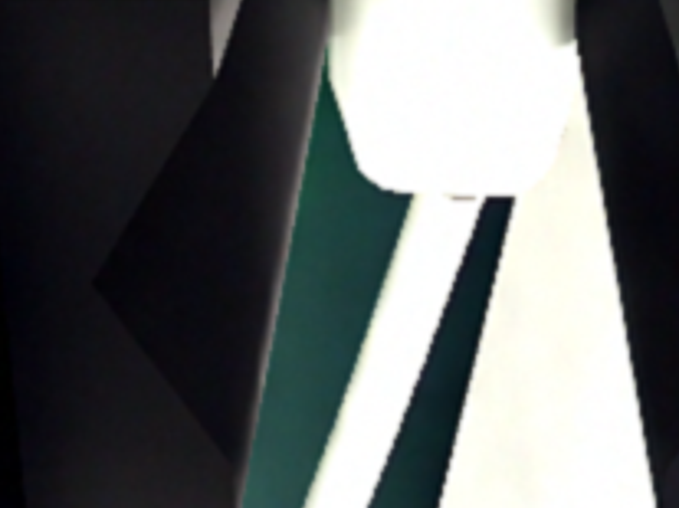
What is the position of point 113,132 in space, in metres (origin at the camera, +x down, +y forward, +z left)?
(-0.004, 0.065, 0.007)

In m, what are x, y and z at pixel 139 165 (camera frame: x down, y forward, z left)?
(-0.003, 0.066, 0.007)

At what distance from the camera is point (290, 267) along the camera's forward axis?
44.8cm

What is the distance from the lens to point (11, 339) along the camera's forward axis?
0.225 ft

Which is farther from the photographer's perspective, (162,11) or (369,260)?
(369,260)

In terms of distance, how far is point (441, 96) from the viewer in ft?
0.40

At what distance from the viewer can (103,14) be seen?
0.06 m

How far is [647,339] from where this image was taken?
78 mm

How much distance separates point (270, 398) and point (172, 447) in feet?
1.31

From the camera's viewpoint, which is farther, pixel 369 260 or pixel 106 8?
pixel 369 260

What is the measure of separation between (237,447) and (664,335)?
0.057ft

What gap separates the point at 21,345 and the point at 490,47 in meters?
0.06

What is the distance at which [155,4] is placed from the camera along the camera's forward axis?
0.208 feet

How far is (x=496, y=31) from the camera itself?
11.9 centimetres

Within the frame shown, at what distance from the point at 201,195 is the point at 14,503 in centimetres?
1.8

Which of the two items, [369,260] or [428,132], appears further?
[369,260]

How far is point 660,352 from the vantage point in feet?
0.25
